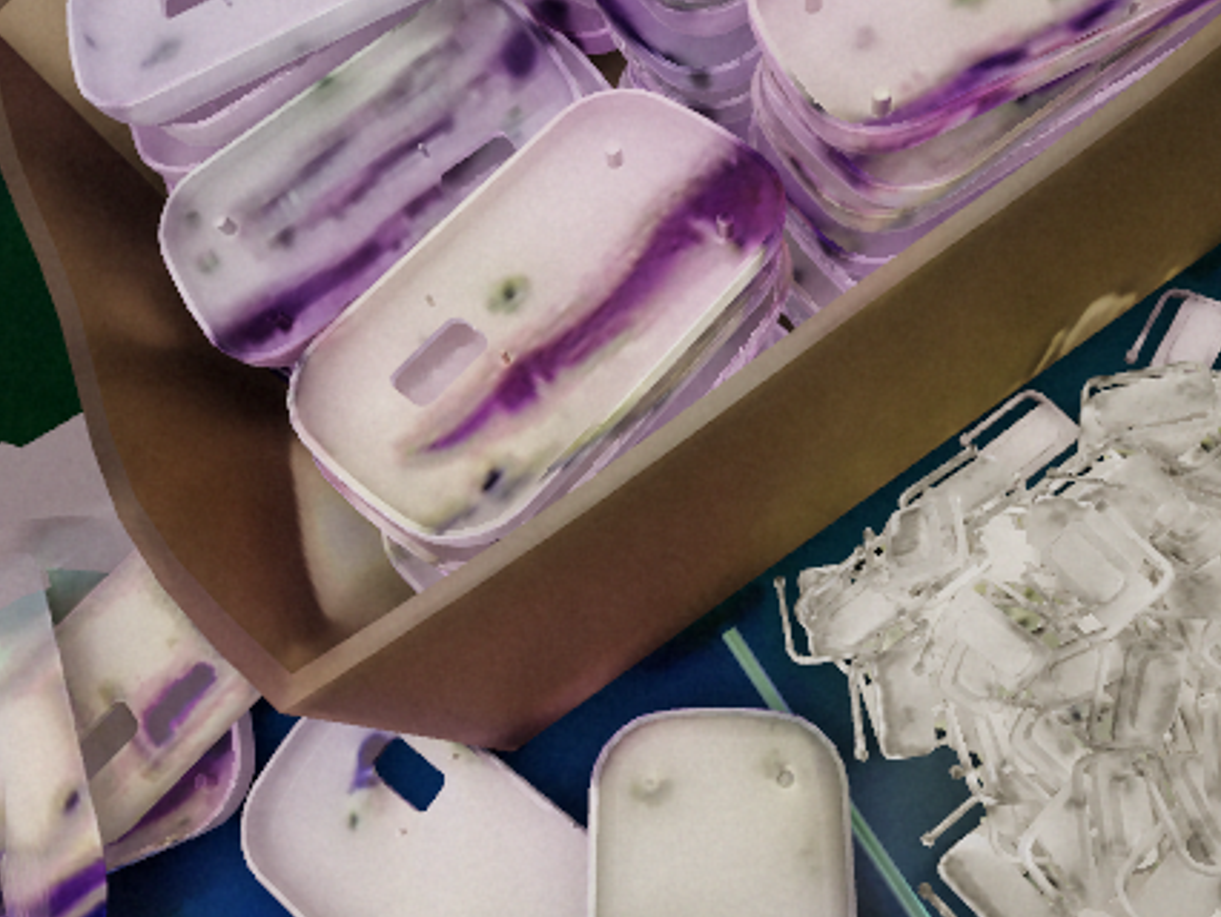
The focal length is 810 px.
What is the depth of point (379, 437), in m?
0.132
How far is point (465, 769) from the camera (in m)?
0.169
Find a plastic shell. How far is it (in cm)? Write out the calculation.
Pixel: (574, 319)
Edges: (358, 492), (722, 129)
Size in pixels = √((722 − 358)² + (492 − 129)²) = 514 px
Real size ≈ 8.9 cm
Depth = focal length × real size ÷ size in pixels = 810 × 8.9 ÷ 514 = 14.0 cm
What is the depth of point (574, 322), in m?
0.138
